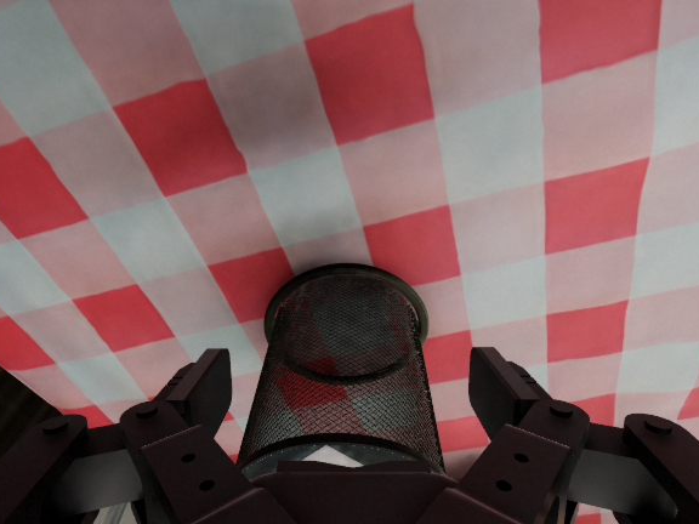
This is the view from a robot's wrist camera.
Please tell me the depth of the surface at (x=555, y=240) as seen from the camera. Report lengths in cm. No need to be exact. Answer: 20 cm.
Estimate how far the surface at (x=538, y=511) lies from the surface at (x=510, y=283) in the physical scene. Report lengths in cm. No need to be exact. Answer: 16 cm.
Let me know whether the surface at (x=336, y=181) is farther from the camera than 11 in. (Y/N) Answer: N.
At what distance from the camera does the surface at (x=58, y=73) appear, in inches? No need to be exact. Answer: 6 in.
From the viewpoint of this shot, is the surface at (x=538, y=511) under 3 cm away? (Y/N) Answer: N.
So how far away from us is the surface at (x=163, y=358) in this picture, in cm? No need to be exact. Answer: 24 cm.
